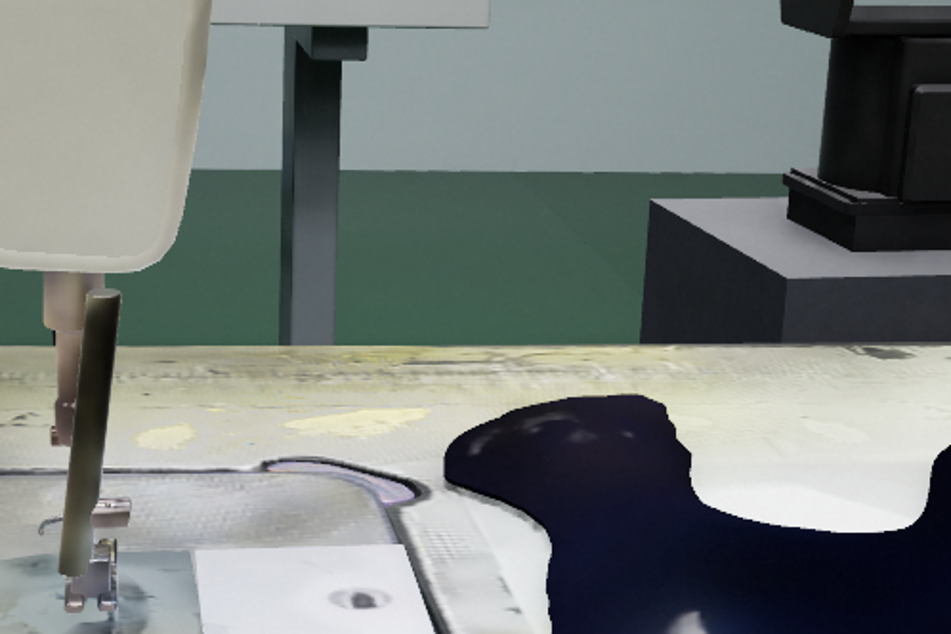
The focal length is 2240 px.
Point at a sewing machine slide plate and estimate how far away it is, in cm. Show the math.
Position in the image: (253, 613)
Opposite edges: (200, 607), (421, 599)
Size in pixels = sqrt((421 - 200)^2 + (607 - 599)^2) = 221 px
Actual size ≈ 4.5 cm
Depth = focal length * actual size / size in pixels = 2240 * 4.5 / 221 = 45.6 cm
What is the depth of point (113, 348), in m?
0.41
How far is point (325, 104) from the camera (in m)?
1.89
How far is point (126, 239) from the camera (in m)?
0.40
